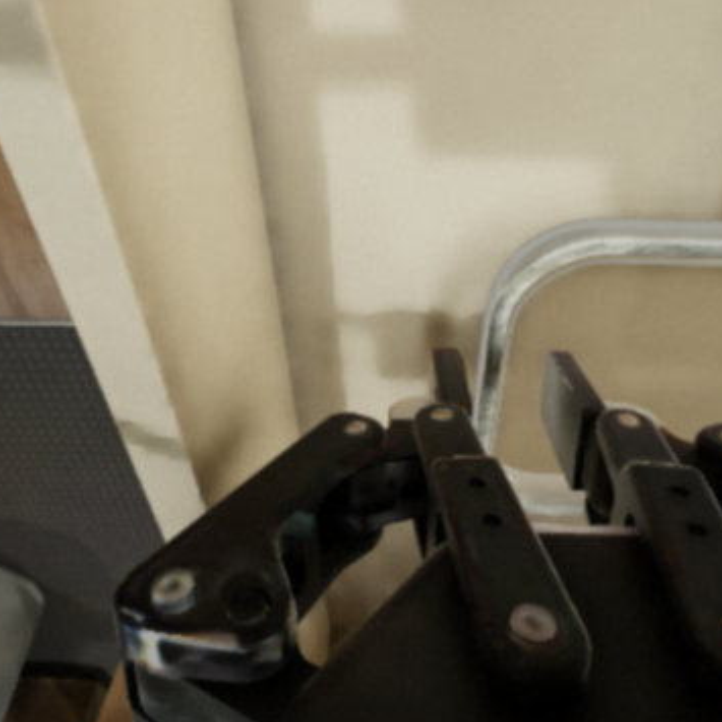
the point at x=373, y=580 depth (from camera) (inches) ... 11.4
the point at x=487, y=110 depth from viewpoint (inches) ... 5.5
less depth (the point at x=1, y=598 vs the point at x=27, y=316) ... point at x=27, y=316
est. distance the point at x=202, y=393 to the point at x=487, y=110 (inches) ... 3.8
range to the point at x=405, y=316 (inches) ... 7.3
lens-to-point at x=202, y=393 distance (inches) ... 4.8
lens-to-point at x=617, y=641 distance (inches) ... 3.0
